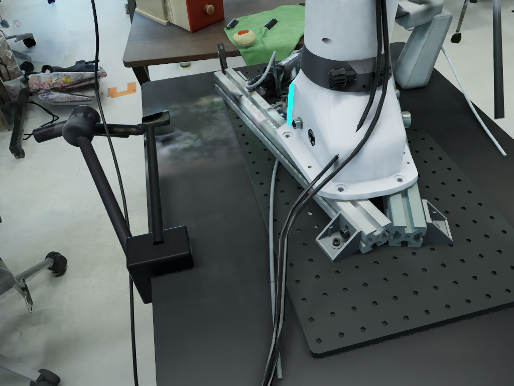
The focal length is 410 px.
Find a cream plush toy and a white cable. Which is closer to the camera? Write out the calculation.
Cream plush toy: at (249, 39), depth: about 97.6 cm
White cable: at (455, 72), depth: about 76.8 cm
Compare the depths: 76.8 < 97.6
Closer: white cable
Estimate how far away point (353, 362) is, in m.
0.439
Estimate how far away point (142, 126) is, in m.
0.700
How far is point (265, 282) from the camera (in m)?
0.514
